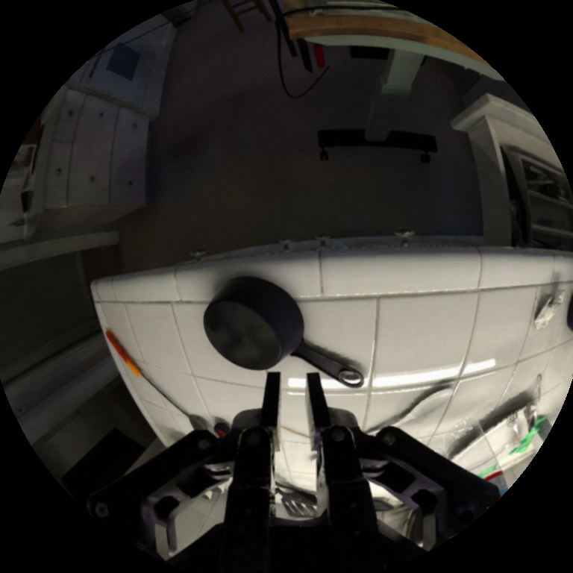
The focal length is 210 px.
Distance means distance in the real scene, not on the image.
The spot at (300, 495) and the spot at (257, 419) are 44.2 cm apart.
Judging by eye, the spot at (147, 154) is 112.7 cm from the camera.
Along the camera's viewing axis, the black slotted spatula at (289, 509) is 27.6 cm out.
